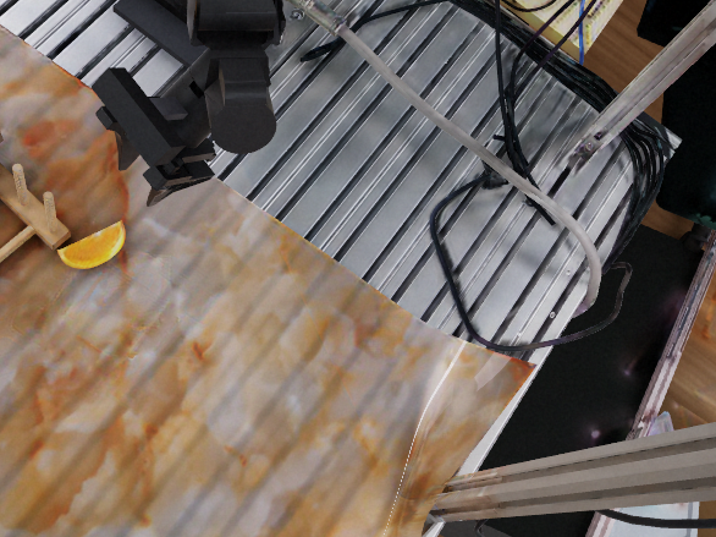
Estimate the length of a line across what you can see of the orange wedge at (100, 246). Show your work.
Actual size ≈ 6.8 cm
Opposite edges: (64, 263), (125, 235)
Apparent size = sqrt((125 - 64)^2 + (263 - 235)^2) = 67 px
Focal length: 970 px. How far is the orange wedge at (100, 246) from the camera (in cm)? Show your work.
Distance = focal length * actual size / apparent size = 970 * 6.8 / 67 = 98.4 cm
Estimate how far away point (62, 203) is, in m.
1.048
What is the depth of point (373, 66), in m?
1.153
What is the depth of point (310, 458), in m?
1.011
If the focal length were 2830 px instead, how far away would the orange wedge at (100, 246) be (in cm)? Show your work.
Distance = focal length * actual size / apparent size = 2830 * 6.8 / 67 = 287.2 cm
